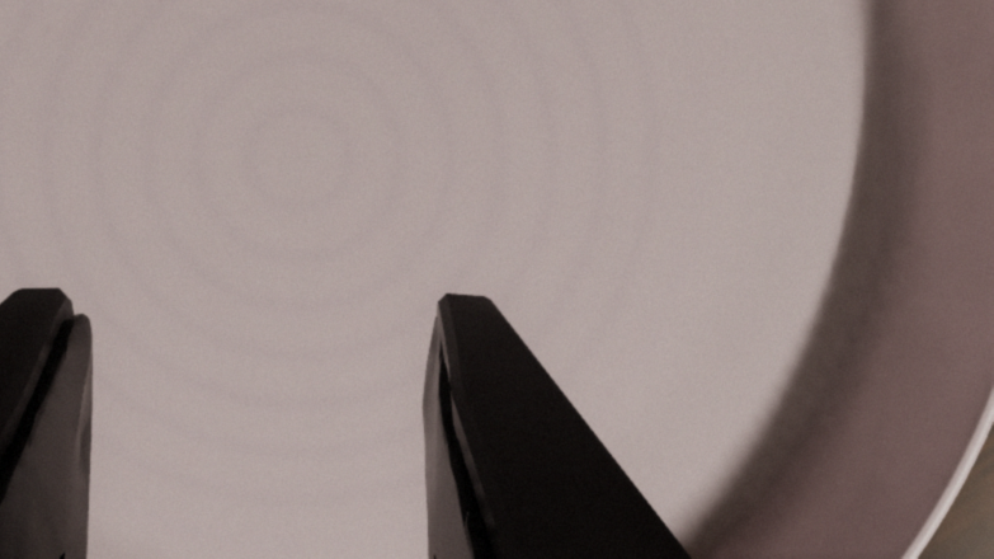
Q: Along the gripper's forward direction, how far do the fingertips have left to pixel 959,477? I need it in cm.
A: Roughly 3.9 cm.
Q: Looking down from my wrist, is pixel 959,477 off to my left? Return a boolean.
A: False
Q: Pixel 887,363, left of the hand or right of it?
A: That's right.
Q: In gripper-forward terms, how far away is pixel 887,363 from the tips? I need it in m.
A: 0.057 m forward.
